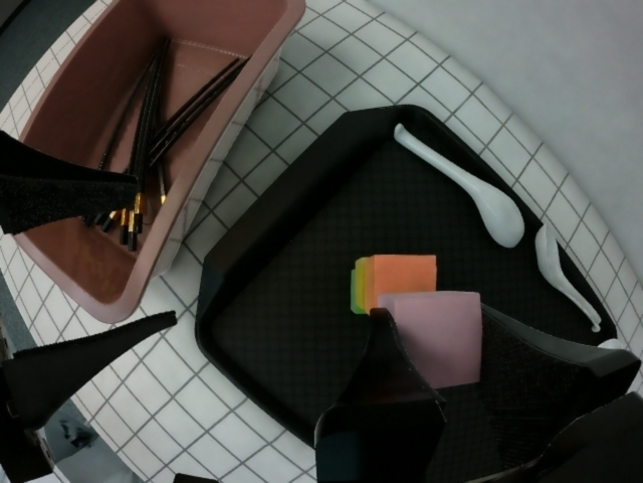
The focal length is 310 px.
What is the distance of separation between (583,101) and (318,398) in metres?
0.363

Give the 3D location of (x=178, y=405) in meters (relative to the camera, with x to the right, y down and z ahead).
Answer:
(-0.139, 0.158, 0.248)

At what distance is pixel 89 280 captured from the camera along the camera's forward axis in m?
0.188

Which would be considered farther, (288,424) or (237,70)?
(237,70)

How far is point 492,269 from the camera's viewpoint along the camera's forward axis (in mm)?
256

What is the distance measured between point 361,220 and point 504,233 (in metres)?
0.131

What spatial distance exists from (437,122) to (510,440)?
262 mm

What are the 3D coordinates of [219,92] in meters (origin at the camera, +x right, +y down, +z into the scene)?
(-0.097, -0.143, 0.260)

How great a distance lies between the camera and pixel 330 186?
253 mm

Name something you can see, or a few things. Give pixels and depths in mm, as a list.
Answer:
- white spoon (555, 275): 252 mm
- yellow cube (361, 275): 193 mm

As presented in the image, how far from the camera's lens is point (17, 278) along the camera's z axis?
0.862 feet

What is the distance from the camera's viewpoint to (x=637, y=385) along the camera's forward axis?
23.7 cm

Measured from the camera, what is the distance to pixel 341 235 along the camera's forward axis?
0.856ft

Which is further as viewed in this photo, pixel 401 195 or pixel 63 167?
pixel 401 195

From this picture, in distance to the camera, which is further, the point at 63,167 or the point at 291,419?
the point at 291,419

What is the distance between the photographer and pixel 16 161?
7.0 cm

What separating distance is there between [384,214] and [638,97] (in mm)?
257

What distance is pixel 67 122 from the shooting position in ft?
0.751
